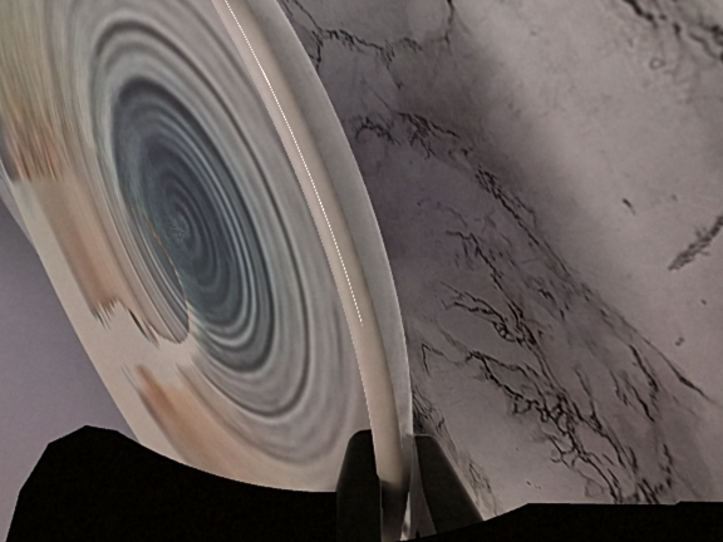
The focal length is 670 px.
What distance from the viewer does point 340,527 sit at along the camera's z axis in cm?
8.7

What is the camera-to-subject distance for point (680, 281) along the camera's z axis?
197 mm

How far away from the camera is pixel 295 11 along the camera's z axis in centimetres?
24.9

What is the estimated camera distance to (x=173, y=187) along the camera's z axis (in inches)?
6.47

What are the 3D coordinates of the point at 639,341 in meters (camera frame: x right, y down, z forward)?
(0.089, 0.023, 0.217)

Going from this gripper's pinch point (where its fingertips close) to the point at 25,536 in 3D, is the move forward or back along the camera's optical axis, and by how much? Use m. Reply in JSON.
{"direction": "back", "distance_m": 0.101}

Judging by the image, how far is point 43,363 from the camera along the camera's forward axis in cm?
65.8

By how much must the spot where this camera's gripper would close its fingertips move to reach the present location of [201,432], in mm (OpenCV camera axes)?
(-58, 21, 103)

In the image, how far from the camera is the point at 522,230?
0.744 feet

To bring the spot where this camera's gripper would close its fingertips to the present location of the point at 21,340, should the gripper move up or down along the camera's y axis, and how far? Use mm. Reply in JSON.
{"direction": "down", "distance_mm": 37}

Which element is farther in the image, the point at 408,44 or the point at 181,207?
the point at 408,44

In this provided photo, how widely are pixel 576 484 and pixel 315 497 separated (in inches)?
11.04

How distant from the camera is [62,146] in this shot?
8.56 inches

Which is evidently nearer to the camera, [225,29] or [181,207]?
[225,29]

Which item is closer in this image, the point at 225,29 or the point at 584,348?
the point at 225,29

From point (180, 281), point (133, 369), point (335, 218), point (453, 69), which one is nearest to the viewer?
point (335, 218)

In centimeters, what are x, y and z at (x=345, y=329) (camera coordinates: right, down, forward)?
(-0.3, 1.1, 12.5)

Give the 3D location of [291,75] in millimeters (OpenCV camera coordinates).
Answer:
(-9, -24, 83)

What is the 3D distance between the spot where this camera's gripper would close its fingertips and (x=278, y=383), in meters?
0.053

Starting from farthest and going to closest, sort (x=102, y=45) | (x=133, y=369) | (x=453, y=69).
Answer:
(x=133, y=369) → (x=453, y=69) → (x=102, y=45)

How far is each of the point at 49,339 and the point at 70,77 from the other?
0.546 m

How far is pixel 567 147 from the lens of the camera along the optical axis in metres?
0.201

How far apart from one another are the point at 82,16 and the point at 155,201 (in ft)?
0.160

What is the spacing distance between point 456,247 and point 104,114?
5.19 inches

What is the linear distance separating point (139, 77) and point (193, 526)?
0.501ft

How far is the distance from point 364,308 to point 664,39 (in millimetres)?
127

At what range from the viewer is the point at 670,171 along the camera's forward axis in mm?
183
